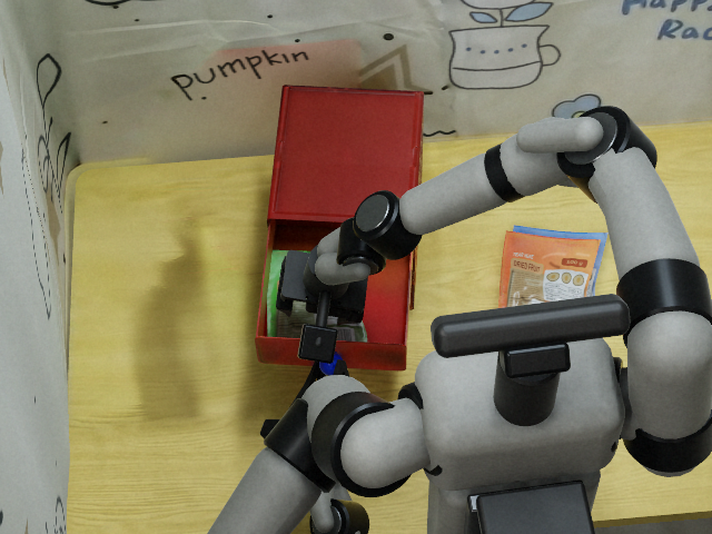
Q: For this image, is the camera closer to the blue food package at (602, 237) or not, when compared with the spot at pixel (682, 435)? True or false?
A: false
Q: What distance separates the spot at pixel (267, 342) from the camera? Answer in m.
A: Estimated at 2.09 m.
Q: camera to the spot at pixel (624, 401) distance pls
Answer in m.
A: I'd say 1.68 m.
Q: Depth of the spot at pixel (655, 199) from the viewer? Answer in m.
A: I'd say 1.67 m.
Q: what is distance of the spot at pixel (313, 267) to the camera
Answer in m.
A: 2.02 m from the camera.
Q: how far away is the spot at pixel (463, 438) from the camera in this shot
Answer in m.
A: Roughly 1.64 m from the viewpoint.
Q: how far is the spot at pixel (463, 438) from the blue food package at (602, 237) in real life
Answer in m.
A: I'd say 0.82 m.
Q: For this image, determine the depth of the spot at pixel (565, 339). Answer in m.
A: Roughly 1.54 m from the viewpoint.
